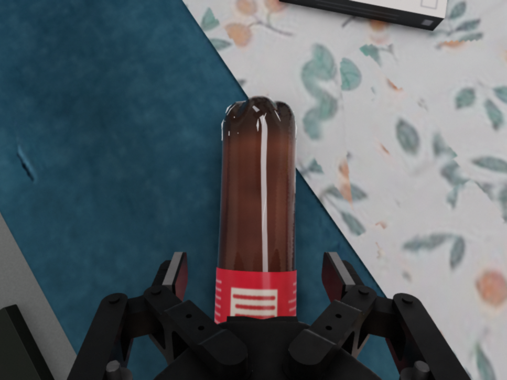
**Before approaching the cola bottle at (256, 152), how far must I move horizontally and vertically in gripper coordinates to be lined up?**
right by 0.2 centimeters; up by 6.2 centimeters

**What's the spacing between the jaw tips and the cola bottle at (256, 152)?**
7.3 centimeters

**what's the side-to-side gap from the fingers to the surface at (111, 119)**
left by 12.3 centimeters

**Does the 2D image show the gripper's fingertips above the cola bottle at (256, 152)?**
no

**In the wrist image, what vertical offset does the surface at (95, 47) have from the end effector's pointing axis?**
up by 13.8 centimeters

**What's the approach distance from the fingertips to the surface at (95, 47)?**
14.1 centimeters

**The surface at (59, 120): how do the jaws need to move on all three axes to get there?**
left by 16.9 centimeters; up by 7.6 centimeters; forward by 11.0 centimeters

